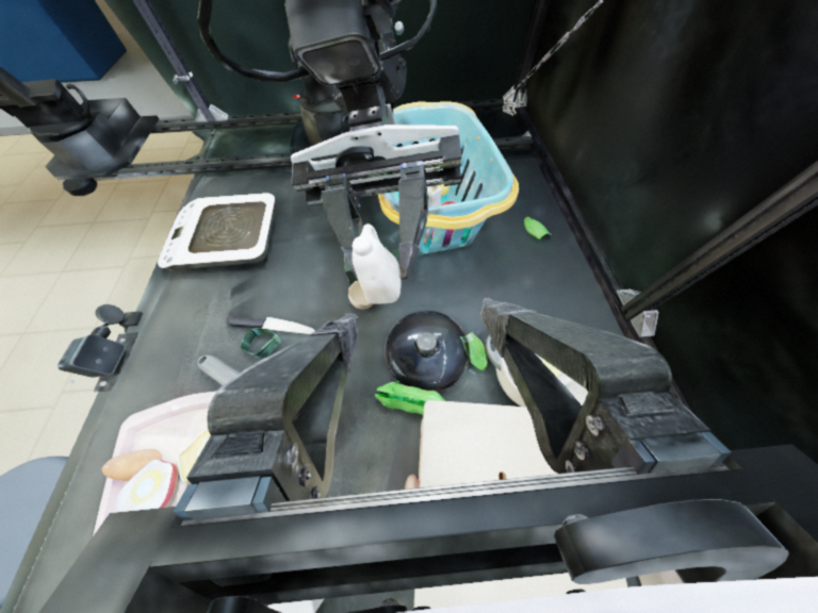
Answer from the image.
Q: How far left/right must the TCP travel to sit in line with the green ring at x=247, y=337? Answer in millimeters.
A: 221 mm left.
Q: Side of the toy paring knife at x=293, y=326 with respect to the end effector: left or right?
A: Left.
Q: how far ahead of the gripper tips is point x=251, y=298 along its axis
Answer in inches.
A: 10.7 in.
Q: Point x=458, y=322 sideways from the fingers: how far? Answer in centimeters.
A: 8.5 cm right.
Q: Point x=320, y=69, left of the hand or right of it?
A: Left.
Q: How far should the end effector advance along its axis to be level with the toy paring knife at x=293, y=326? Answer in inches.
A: 8.5 in.
